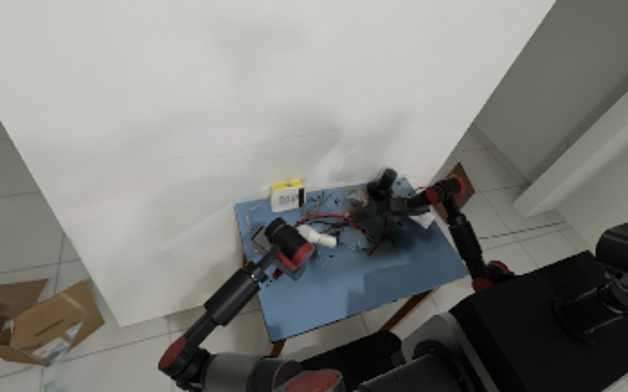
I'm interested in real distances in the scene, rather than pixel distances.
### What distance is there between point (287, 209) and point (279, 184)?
~89 mm.

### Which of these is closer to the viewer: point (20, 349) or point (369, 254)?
Point (369, 254).

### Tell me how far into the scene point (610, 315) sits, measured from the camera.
~427 mm.

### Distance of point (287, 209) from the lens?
~1148 mm.

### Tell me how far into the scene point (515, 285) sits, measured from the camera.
~502 mm.

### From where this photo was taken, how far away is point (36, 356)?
~1361 mm.

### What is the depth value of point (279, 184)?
~1132 mm.

